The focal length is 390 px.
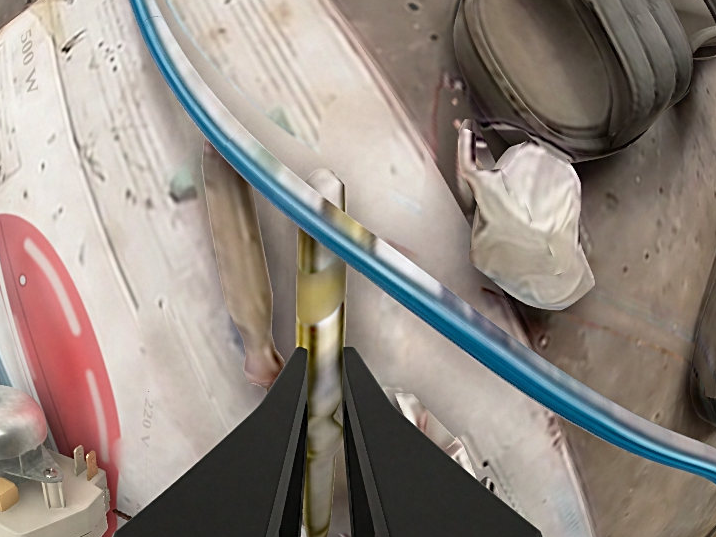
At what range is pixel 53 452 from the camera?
11.4 centimetres

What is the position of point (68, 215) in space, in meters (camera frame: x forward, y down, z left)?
(0.117, -0.017, 0.108)

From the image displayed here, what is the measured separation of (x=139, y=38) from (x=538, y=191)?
0.513ft

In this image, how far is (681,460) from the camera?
0.080 m

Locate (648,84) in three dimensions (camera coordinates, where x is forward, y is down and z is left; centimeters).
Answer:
(9.3, -5.6, -9.7)

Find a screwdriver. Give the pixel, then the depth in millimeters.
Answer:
(226,216), 108 millimeters

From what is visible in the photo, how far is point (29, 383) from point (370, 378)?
0.463ft

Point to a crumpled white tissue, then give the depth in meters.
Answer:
(537, 201), 0.105 meters

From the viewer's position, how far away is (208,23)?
12.0 cm

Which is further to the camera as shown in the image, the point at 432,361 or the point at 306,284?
the point at 432,361

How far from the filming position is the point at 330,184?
10.8 cm

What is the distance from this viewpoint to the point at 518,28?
0.113m

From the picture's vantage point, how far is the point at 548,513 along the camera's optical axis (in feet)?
0.438

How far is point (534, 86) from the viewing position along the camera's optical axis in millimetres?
113

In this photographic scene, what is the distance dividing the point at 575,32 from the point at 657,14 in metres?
0.035

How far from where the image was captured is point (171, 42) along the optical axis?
10.4 centimetres

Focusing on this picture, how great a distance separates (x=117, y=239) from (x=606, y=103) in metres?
0.187

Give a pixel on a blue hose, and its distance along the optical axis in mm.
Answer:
[701,457], 79 mm

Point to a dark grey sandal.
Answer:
(545, 52)

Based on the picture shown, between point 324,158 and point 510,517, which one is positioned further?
point 324,158

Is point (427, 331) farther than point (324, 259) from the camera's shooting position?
Yes
